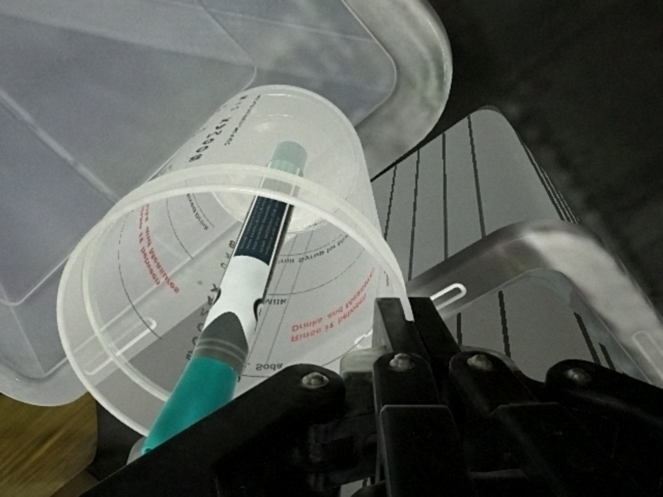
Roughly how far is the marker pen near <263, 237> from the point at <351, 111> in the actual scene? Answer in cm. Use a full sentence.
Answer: Measured in 3D, the distance from the marker pen near <263, 237> to the point at <351, 111> is 16.3cm.
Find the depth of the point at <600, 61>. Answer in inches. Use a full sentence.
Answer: From the lens, the point at <600, 61> is about 24.3in away.
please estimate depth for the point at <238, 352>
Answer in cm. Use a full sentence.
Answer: The point at <238, 352> lies at roughly 18.7cm from the camera.
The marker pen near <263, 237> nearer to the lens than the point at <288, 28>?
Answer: yep
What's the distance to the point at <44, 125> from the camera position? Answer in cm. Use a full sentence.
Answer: From the viewpoint of this photo, the point at <44, 125> is 38.3cm away.
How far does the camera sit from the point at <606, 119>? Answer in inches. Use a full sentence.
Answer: The range from the camera to the point at <606, 119> is 25.6in.
